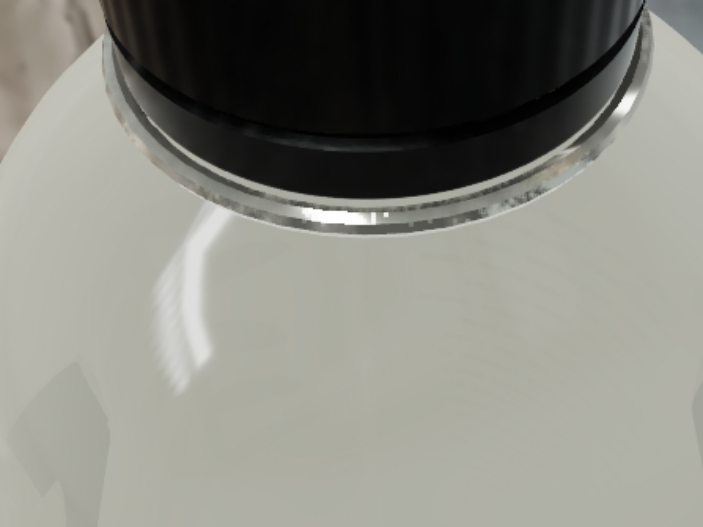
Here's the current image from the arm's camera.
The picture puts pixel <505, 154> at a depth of 49mm.
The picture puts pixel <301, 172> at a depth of 49mm.
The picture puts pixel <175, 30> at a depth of 46mm.
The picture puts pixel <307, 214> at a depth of 51mm.
